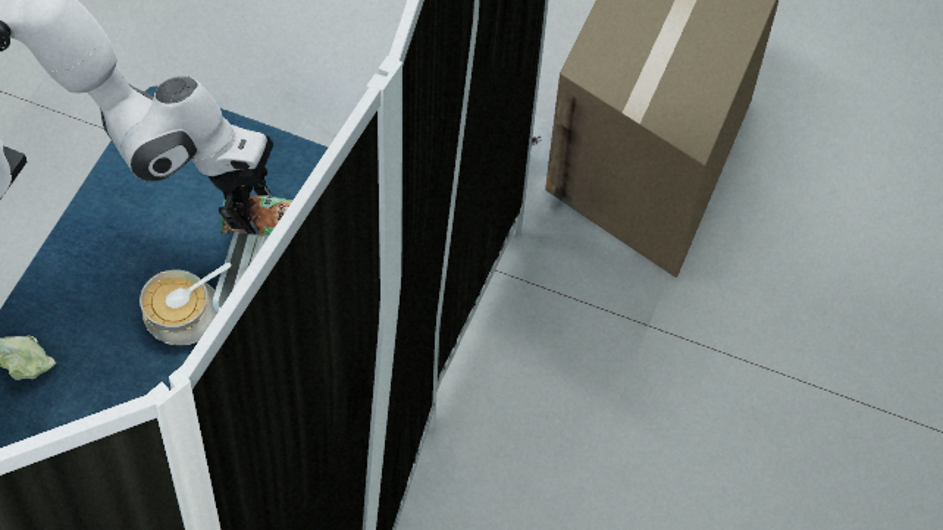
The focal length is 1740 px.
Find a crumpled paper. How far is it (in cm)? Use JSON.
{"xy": [27, 366], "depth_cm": 297.9}
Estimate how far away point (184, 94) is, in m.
2.82
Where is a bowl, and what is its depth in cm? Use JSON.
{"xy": [194, 320], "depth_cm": 300.4}
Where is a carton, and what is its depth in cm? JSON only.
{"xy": [679, 87], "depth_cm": 370.7}
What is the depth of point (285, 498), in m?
2.35
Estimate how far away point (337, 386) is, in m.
2.36
